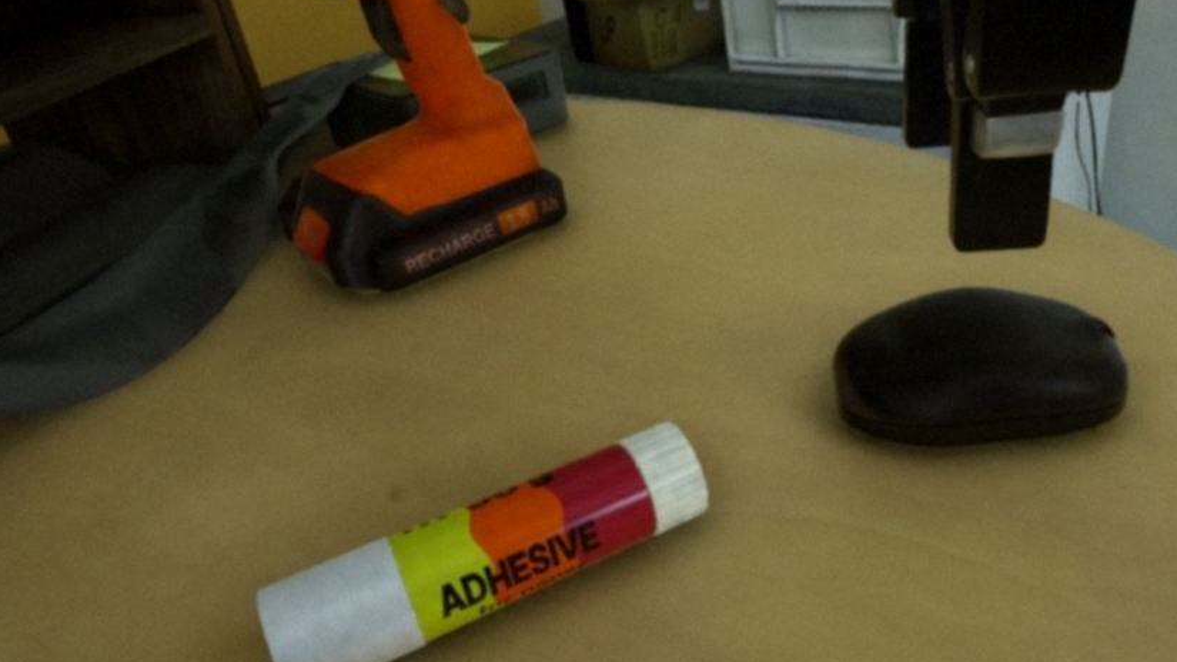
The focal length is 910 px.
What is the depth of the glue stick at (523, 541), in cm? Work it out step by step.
True size ≈ 8.1 cm
Edge pixels: (406, 590), (700, 467)
Size in pixels = √((700 - 406)² + (590 - 467)²) = 319 px
Distance = focal length × true size / size in pixels = 910 × 8.1 / 319 = 23.1 cm
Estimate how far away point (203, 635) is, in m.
0.25
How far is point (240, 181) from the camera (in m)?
0.48
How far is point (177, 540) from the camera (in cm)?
28.2
